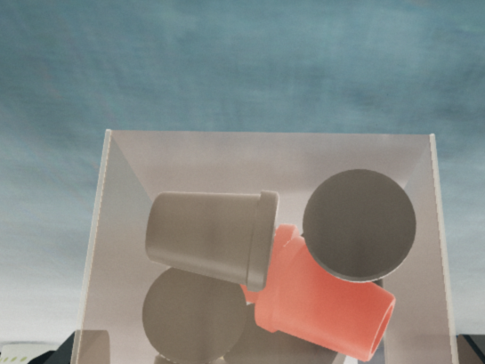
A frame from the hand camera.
Is point (x=44, y=350) on the left or right of the gripper as seen in the photo?
left
How far laterally do the gripper fingers have to travel to be aligned with point (x=26, y=357) (centimeters)? Digits only. Count right as positive.
-22.4
Is point (x=44, y=350) beyond where the jaws end up after a 48 centimetres advance along their pointing direction? Answer yes or no.
no
point (x=17, y=359) relative to the jaws, all three axes please
[centimeters] Digits only. Count right and up and forward as positive.
(-23.1, -15.0, 33.3)
Determine the axial distance between the fingertips and point (x=26, y=357). [centimeters] Digits only.
33.4
